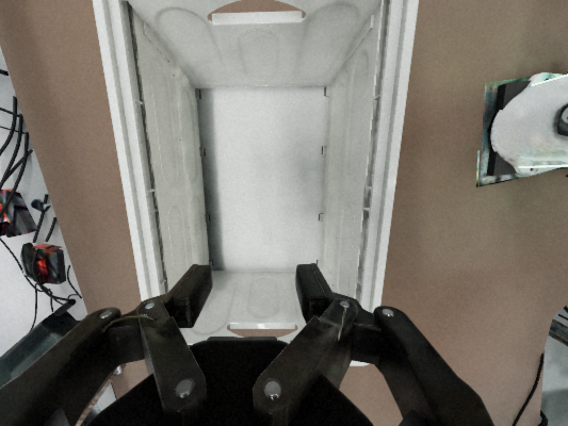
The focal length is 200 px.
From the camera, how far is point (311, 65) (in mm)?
322

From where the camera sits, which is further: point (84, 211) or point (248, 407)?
point (84, 211)

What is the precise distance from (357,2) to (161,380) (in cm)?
31.8

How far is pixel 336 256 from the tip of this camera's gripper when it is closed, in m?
0.21

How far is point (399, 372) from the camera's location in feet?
0.27

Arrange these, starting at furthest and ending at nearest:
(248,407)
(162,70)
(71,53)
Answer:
(71,53) > (162,70) > (248,407)

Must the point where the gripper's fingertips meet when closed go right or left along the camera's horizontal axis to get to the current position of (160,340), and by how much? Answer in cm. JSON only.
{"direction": "left", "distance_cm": 2.2}

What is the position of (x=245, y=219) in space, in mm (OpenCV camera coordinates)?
(-92, 15, 436)

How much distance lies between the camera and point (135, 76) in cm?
19.9

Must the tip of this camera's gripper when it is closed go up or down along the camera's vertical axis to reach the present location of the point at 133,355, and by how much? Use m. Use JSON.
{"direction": "down", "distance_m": 0.021}

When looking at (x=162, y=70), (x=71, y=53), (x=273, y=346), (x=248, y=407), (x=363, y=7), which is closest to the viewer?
(x=248, y=407)

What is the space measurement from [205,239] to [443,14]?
2.050 ft

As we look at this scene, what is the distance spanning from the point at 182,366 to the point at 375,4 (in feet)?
1.06

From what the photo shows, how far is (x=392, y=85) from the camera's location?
20.5 cm

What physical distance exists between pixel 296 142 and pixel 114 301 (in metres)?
0.59

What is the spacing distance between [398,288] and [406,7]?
1.695 feet

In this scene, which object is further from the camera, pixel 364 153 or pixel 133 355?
pixel 364 153

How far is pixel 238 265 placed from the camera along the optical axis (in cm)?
45.8

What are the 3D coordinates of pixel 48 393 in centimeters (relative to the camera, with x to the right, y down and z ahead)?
(-7.6, 5.8, 5.7)

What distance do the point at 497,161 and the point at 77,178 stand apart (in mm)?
880

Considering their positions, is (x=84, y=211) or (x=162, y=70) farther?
(x=84, y=211)

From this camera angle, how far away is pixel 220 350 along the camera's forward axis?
0.08 meters

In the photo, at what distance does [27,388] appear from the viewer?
5.5cm

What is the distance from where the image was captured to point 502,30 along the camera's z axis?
1.370 ft

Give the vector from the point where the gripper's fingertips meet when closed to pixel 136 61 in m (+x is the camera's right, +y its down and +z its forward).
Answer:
(-0.133, -0.211, 0.030)

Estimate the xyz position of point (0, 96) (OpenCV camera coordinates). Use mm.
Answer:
(-582, -238, 348)

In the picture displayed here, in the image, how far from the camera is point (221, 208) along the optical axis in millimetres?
426
